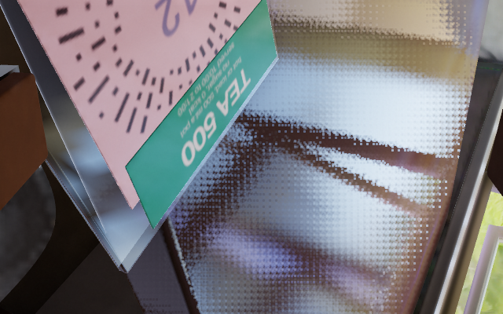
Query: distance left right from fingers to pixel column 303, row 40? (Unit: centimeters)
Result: Right by 1.3 cm
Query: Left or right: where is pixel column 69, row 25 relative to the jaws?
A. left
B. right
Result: A
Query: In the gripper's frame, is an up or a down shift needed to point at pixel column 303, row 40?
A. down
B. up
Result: A
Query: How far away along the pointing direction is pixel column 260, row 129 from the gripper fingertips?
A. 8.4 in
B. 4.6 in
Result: B
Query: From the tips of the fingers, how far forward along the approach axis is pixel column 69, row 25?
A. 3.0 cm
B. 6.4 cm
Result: A
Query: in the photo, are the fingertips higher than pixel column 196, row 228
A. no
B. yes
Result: B
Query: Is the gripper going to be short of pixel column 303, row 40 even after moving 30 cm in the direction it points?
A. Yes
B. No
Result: B
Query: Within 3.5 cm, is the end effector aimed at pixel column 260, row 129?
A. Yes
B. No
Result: B
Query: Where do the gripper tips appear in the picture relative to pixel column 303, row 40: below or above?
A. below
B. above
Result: A
